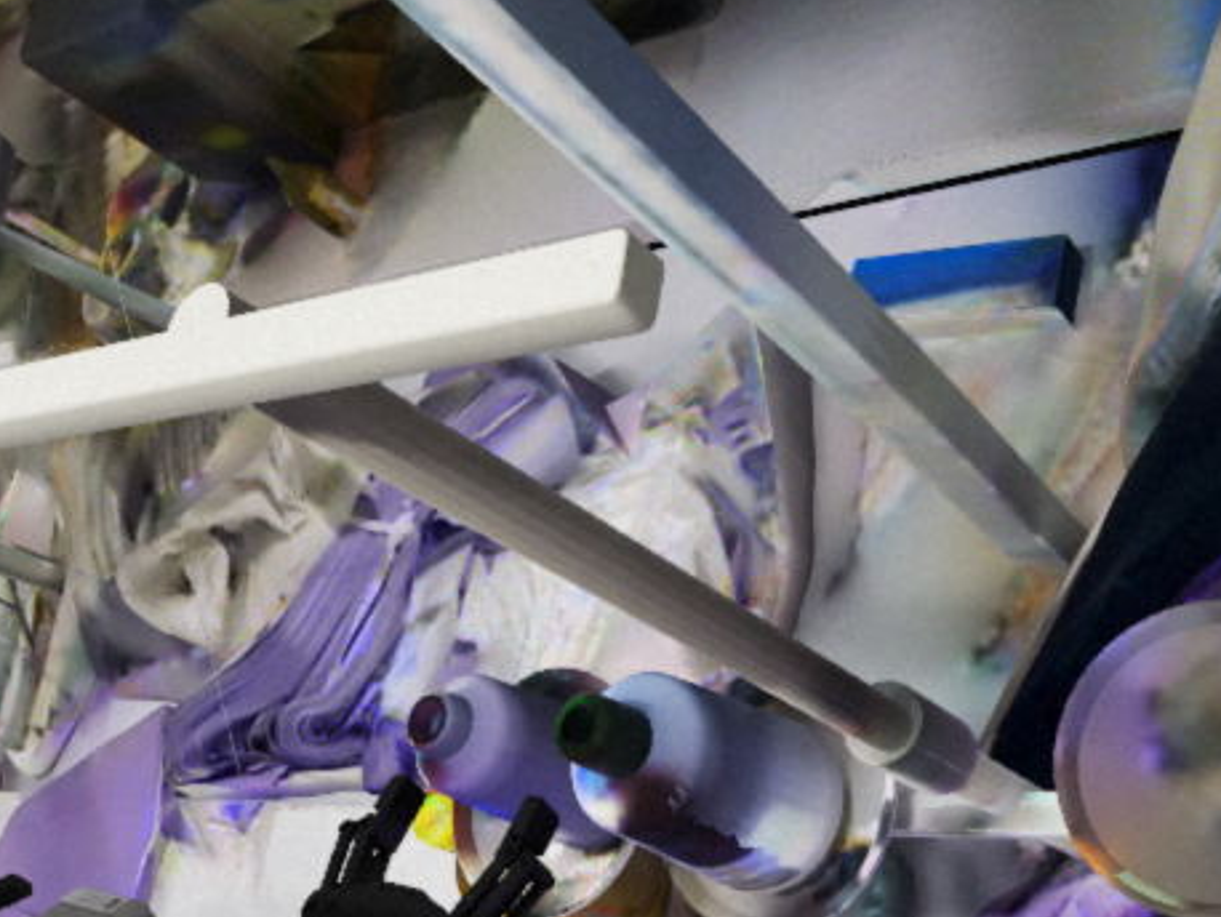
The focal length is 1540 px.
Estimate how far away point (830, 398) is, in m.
1.11
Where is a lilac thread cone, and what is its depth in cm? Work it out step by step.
Pixel: (771, 809)
Endpoints: (659, 855), (732, 698)
Size in pixels = sqrt((732 - 659)^2 + (855 - 698)^2) = 173 px
Actual size: about 6.8 cm
Distance from the camera = focal length * actual size / size in pixels = 1540 * 6.8 / 173 = 60.5 cm
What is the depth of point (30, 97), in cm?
183.1
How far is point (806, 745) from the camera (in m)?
0.64
